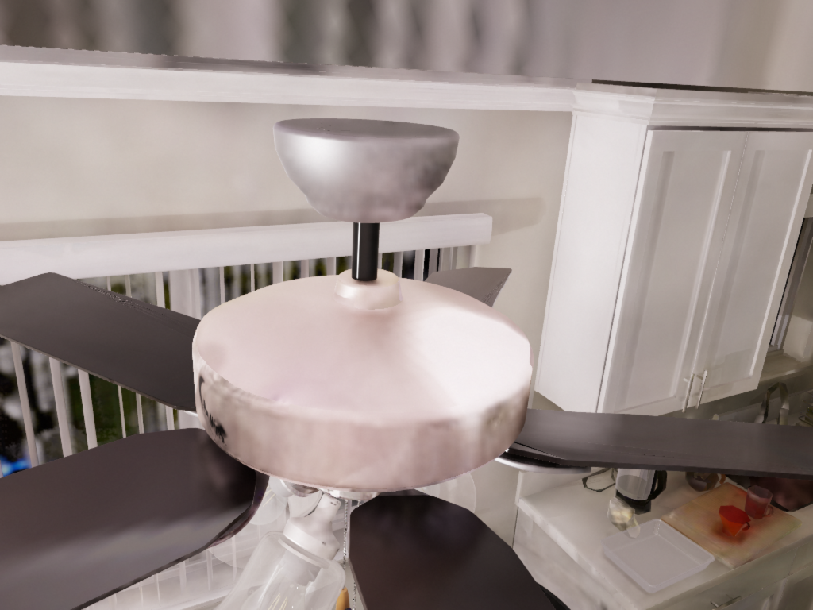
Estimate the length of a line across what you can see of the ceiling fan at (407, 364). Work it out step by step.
Physical size ≈ 26.7 cm
Edge pixels: (193, 364), (533, 364)
Size in the image = 533 - 193 = 340 px
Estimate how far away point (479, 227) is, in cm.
200.3
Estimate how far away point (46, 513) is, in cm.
46.3
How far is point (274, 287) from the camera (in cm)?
62.2
